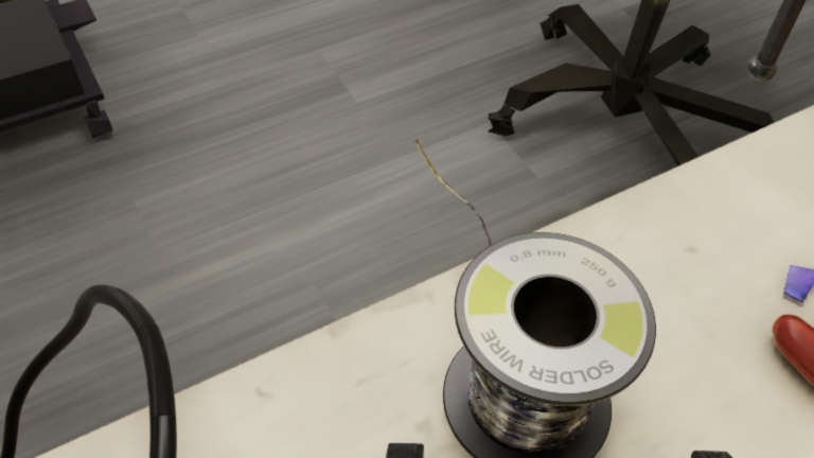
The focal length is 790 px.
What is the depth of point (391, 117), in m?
1.664
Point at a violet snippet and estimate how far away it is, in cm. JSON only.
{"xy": [799, 291], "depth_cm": 28.9}
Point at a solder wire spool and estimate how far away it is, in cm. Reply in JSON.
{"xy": [525, 336], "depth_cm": 21.1}
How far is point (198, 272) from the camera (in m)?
1.405
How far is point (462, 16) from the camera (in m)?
1.883
